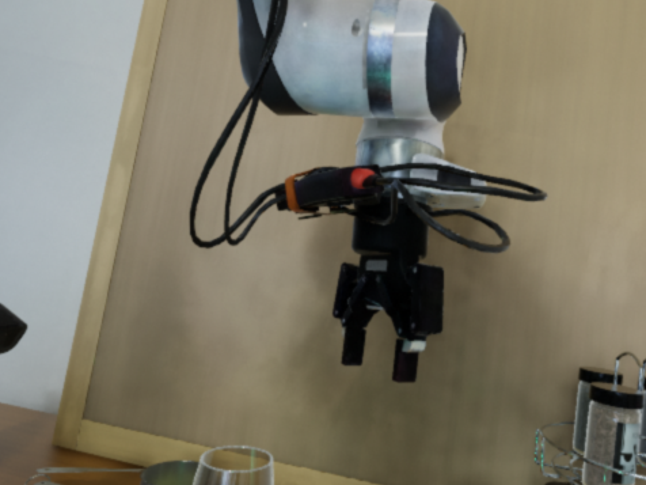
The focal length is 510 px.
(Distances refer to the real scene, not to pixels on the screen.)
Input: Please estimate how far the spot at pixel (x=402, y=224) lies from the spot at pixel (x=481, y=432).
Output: 311 mm
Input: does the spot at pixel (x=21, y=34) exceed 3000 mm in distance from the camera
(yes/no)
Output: No
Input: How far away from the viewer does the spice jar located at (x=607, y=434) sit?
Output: 394 mm
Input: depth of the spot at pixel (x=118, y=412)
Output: 803 mm
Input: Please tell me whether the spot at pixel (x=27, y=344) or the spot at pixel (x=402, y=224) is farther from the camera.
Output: The spot at pixel (x=27, y=344)
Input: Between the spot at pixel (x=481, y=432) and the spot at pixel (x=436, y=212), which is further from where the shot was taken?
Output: The spot at pixel (x=481, y=432)
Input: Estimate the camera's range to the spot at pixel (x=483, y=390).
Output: 605 mm
